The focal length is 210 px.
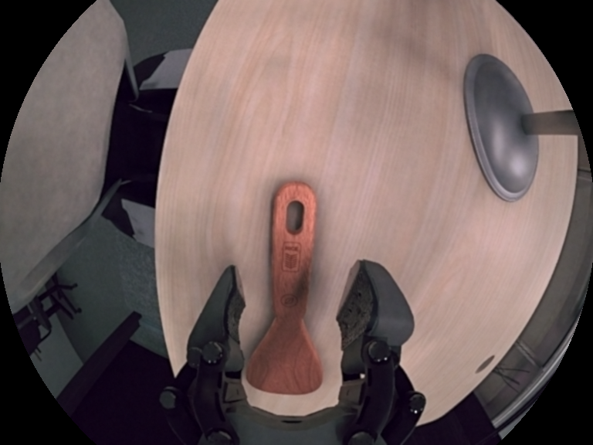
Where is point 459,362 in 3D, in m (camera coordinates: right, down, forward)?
(0.241, 0.208, 0.186)

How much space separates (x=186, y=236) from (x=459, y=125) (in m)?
0.219

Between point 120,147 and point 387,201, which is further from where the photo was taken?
point 120,147

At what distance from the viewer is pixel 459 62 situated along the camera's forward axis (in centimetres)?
9.5

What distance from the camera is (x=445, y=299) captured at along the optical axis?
149 millimetres

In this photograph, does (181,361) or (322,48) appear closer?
(322,48)

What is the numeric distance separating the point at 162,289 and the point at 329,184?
159 mm

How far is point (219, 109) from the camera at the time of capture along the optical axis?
110 mm

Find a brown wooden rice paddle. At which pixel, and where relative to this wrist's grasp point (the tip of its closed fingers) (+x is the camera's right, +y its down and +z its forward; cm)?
(293, 358), offset (-0.1, 9.5, 4.2)

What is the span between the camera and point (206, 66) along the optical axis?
10.1cm

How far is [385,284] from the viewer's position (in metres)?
0.069

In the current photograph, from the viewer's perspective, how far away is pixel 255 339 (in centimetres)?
15.6

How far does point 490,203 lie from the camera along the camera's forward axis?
12.6 centimetres

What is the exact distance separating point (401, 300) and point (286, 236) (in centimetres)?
7.4

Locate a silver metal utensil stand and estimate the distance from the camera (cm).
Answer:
(486,94), 9.2 cm

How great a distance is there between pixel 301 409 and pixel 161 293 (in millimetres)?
234

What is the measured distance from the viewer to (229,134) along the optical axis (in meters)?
0.115

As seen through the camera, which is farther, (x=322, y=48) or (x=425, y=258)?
(x=425, y=258)

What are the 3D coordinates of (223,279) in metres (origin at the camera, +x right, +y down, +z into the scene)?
(-0.035, 0.027, 0.091)
